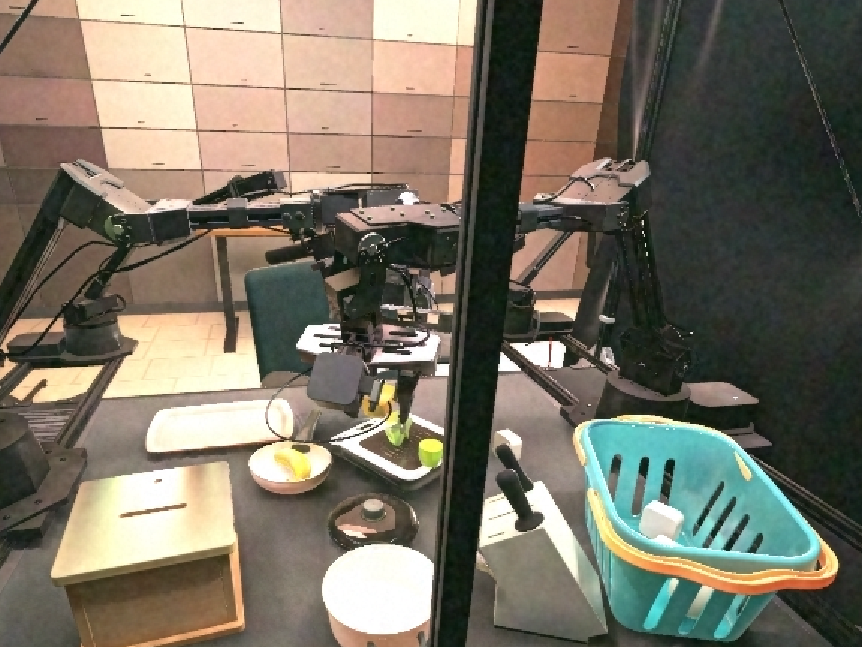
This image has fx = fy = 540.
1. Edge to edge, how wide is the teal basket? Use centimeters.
21.7 centimetres
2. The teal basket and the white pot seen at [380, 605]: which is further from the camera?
The white pot
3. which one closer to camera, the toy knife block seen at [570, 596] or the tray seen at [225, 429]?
The toy knife block
